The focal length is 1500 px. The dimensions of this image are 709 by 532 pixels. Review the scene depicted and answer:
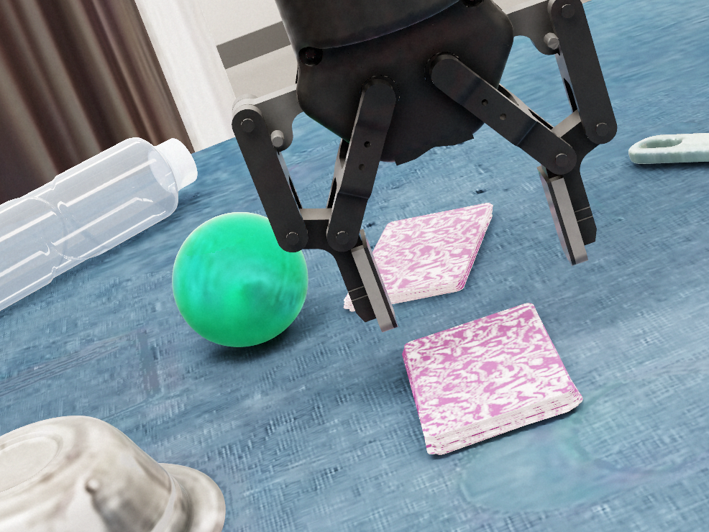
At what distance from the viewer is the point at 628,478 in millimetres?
503

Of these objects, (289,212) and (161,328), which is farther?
(161,328)

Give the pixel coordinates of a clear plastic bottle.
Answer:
[118,203]

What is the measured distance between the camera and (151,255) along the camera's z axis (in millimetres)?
894

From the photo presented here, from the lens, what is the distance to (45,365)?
2.575 feet

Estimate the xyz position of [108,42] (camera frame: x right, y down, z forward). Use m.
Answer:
(-0.177, -0.161, 1.074)

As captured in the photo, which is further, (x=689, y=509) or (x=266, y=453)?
(x=266, y=453)

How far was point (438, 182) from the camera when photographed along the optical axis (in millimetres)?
841

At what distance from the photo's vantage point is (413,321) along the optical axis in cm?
67.9

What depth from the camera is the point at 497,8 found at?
0.552 meters

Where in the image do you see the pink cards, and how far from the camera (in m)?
(518, 364), 0.584 m

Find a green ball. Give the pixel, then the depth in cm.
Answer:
(239, 305), 67.9 cm

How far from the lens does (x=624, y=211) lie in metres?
0.713

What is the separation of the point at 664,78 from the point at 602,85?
0.330 m

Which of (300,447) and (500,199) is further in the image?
(500,199)

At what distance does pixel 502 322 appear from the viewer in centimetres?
62.4

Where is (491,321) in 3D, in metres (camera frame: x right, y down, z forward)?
(0.057, 0.023, 0.628)

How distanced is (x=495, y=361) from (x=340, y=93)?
12.5 centimetres

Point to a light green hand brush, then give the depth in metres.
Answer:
[667,153], 0.742 metres

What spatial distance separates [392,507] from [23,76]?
0.615 metres

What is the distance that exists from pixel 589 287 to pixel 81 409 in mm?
249
